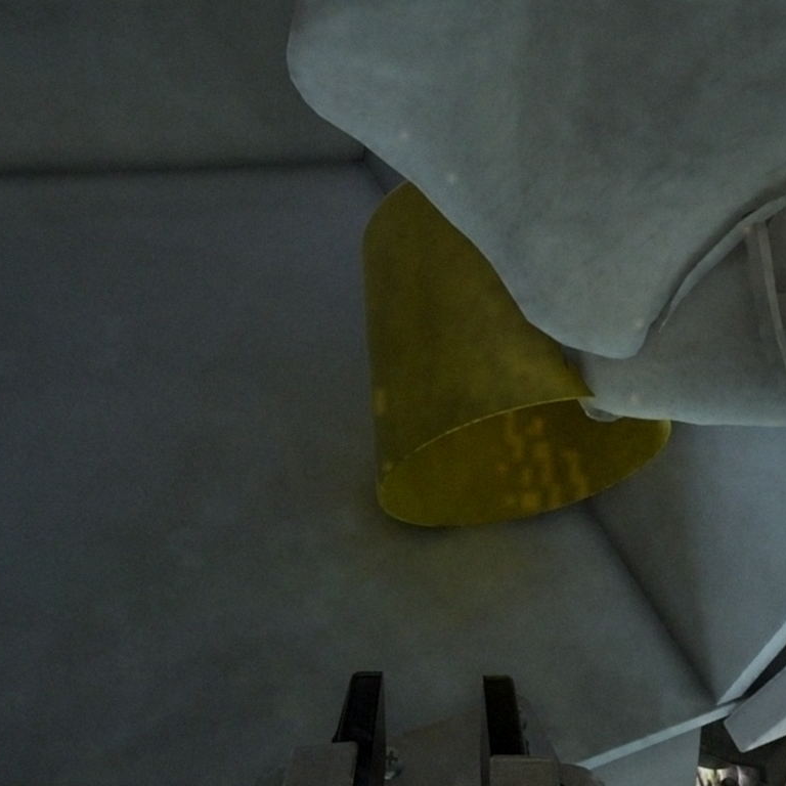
Prompt: How far past the fingertips, in the pointing direction, is point x=95, y=278? Answer in m.
Response: 0.140 metres

Prompt: Where does point x=384, y=373 sit relative to the end effector, in its frame, along all three axes? Answer in m.
Response: left: 0.013 metres, then up: 0.061 metres, then forward: 0.052 metres

Prompt: Which way should you move, and how far in each direction, so you point directly at point x=95, y=278? Answer in m.
Response: left: 0.117 metres, then up: 0.080 metres

Prompt: in gripper frame, up/down to point x=590, y=555? Answer in m.
Response: up: 0.003 metres

Prompt: State whether point x=590, y=555 appears left or right of the gripper.
Response: right

Prompt: Give me the depth of point x=590, y=555. Answer in m.
Response: 0.258 metres

